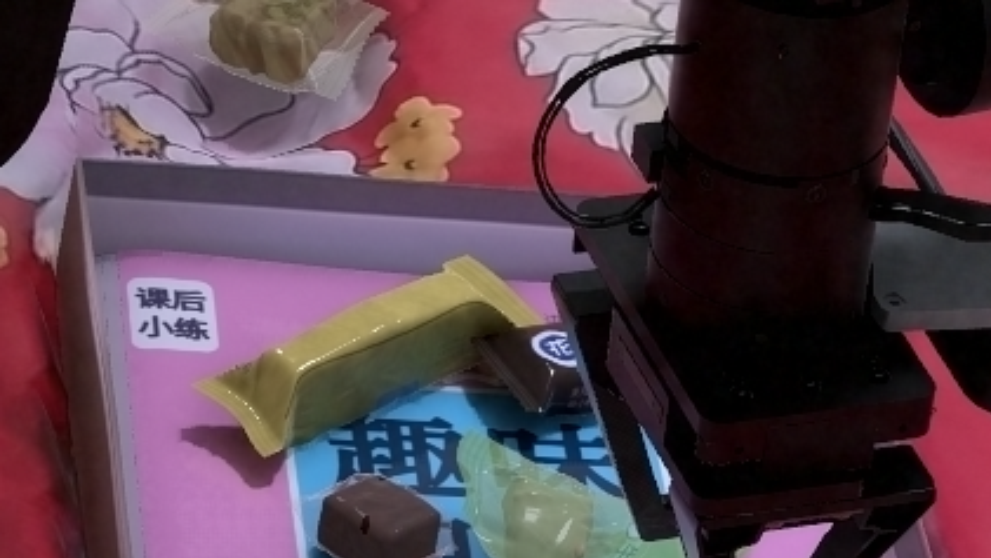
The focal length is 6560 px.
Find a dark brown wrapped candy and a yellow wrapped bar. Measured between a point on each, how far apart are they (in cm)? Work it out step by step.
Dark brown wrapped candy: pixel (375, 514), depth ~ 183.2 cm
Yellow wrapped bar: pixel (344, 368), depth ~ 188.2 cm
Difference in the image plane ~ 4.5 cm
Depth difference = 188.2 - 183.2 = 5.0 cm
Straight-line distance = sqrt(difference in the image plane**2 + depth difference**2) = sqrt(4.5**2 + 5.0**2) = 6.7 cm
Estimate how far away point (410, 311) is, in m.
1.90
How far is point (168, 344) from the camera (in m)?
1.91
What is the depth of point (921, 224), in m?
1.66
